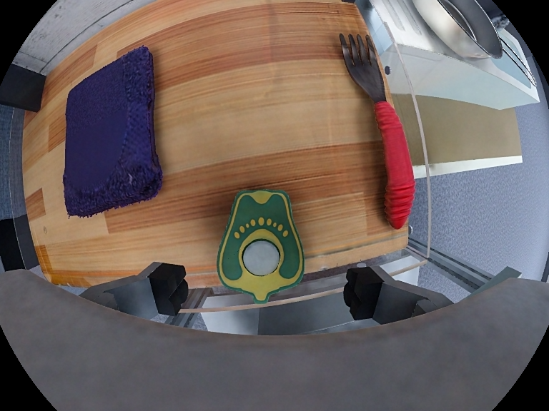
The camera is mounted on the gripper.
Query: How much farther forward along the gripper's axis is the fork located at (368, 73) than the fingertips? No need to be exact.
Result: 0.04 m forward.
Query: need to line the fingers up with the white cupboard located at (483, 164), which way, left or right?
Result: Confirmed: right.
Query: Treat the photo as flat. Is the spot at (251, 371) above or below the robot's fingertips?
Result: The spot at (251, 371) appears below the robot's fingertips in the photo.
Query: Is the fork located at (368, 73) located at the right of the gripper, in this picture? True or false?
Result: True
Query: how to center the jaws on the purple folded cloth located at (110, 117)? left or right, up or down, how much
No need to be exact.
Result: About 0.11 m left and 0.09 m up.
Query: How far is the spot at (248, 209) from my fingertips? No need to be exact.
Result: The spot at (248, 209) is 0.04 m away.
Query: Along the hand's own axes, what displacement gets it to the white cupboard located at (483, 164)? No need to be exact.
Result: You'd move 0.32 m right, 0.08 m up and 0.12 m forward.
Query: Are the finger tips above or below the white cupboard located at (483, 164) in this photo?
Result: The finger tips appear below the white cupboard located at (483, 164) in the photo.
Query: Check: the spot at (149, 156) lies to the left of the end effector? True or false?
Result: True
